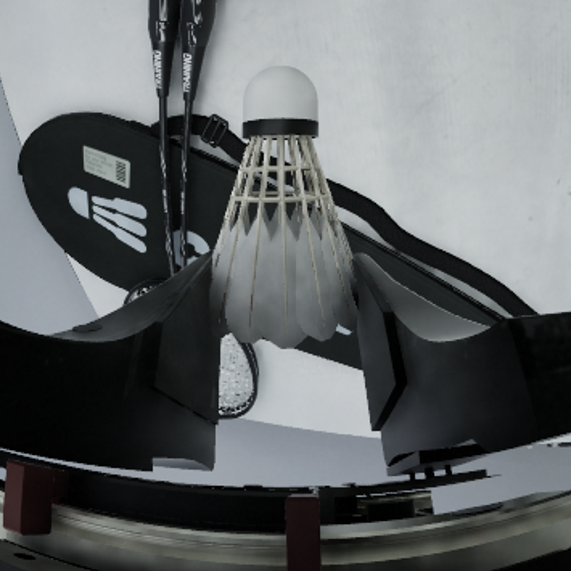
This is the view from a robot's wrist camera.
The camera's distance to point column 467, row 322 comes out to 75 mm.
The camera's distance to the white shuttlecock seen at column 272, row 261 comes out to 116 mm.
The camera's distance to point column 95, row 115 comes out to 329 mm.
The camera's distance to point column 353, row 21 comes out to 226 mm.
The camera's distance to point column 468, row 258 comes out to 308 mm.
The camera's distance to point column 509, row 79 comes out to 212 mm.
